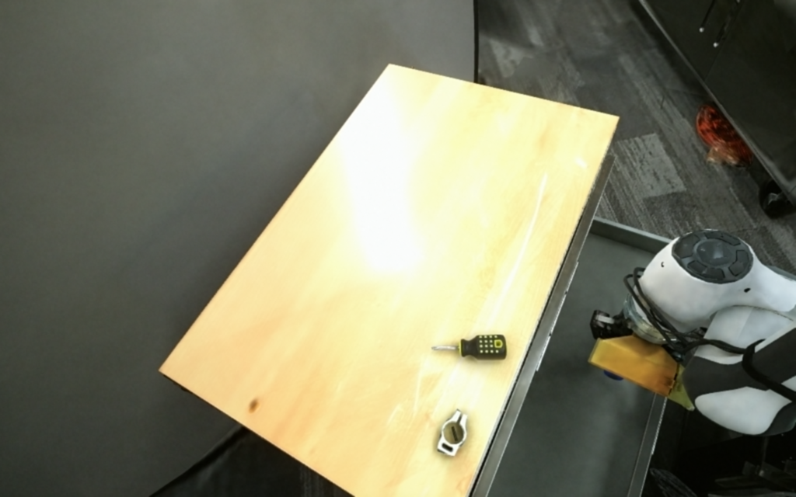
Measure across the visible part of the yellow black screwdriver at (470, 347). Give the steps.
Physical size ≈ 9.8 cm
Edge pixels: (431, 347), (507, 347)
Size in pixels = 507 - 431 = 76 px
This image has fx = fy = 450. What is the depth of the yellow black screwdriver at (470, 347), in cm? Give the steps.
Distance from the camera = focal length · physical size / size in pixels = 450 · 9.8 / 76 = 58.0 cm
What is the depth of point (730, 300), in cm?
48.3
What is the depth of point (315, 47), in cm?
104.7
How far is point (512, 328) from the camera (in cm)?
61.3
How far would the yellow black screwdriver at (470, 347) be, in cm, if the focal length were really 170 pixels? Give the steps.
Distance from the camera = focal length · physical size / size in pixels = 170 · 9.8 / 76 = 21.9 cm
